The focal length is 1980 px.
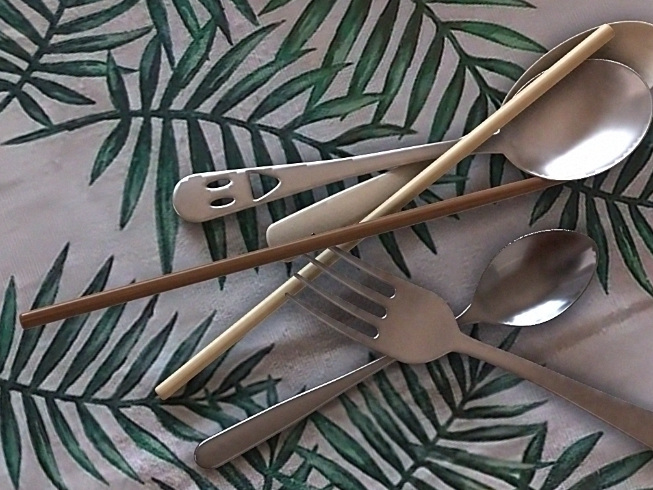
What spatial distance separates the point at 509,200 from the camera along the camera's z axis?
71.2 centimetres

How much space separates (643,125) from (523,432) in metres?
0.115

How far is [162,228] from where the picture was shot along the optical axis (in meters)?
0.699

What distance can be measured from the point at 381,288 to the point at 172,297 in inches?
2.90

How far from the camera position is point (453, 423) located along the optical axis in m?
0.693

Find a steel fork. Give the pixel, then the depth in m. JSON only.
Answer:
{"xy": [422, 329], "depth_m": 0.692}

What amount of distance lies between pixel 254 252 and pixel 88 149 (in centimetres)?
7.9

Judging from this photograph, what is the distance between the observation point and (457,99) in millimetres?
718

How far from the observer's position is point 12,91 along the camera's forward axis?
705mm

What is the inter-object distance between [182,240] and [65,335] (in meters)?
0.053

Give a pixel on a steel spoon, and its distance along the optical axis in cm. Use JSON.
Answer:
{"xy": [561, 276], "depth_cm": 69.8}

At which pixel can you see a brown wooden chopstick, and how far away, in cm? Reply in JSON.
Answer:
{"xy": [29, 318], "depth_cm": 64.3}

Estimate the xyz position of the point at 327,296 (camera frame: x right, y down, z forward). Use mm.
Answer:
(0, 18, 685)

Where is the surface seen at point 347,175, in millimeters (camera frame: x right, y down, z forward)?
(7, -24, 699)

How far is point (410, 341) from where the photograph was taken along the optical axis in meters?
0.692

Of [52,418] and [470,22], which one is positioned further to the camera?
[470,22]

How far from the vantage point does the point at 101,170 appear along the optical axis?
0.702 m

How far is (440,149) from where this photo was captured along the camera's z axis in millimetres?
702
